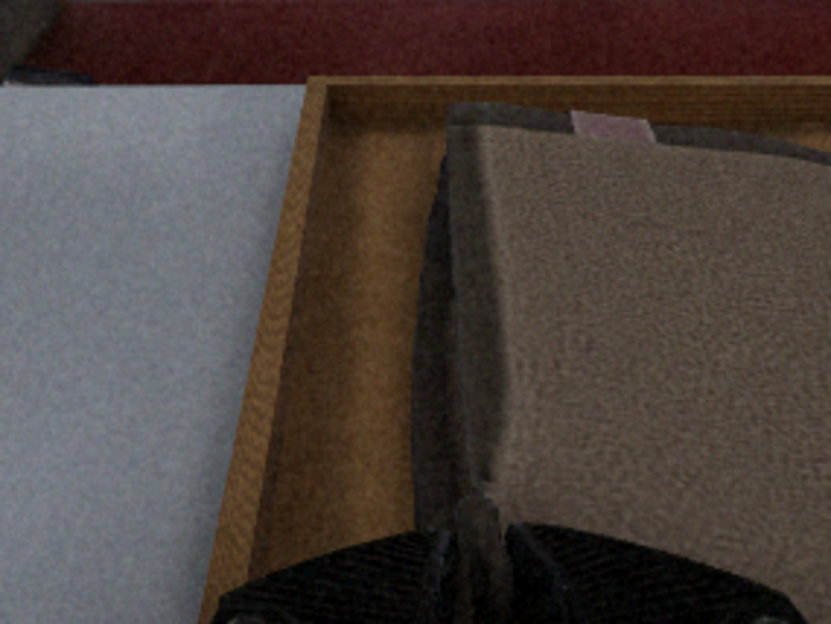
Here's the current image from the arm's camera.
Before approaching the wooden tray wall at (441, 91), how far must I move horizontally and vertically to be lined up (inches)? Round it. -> left 0 inches, then up 4 inches
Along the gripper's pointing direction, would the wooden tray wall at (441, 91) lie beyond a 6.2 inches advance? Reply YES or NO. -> YES
